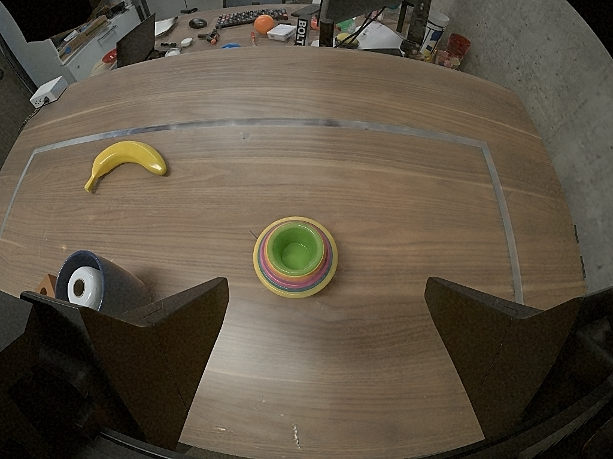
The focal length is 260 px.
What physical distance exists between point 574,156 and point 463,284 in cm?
42.1

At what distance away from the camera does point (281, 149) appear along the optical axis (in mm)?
374

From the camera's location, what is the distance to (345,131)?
39.0 centimetres

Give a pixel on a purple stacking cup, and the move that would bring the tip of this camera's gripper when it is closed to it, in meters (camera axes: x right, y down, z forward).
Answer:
(288, 281), offset (-0.026, 0.022, 0.132)

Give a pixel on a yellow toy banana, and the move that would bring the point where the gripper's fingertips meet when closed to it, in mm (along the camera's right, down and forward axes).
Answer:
[136, 149], offset (-277, -152, 233)

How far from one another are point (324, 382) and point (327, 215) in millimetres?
204

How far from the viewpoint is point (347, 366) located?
26.7cm

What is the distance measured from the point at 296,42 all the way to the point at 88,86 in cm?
64.2

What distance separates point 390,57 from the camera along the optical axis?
19.12 inches

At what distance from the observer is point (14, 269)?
0.943 ft

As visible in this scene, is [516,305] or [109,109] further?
[109,109]

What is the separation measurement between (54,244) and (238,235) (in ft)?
1.173

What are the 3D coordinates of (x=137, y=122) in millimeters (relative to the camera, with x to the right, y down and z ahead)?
(-324, -205, 405)

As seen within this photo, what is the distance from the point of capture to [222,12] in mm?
924

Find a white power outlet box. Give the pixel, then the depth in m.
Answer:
(47, 94), 0.435 m

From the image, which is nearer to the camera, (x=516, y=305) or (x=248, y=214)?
(x=516, y=305)

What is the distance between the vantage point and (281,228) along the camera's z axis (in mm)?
245

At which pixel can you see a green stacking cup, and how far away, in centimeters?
[299,256], 26.4 centimeters

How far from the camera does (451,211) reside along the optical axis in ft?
1.119

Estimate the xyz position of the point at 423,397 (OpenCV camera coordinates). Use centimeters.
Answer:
(14.0, 20.2, 25.0)

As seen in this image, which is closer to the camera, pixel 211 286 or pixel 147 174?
pixel 211 286
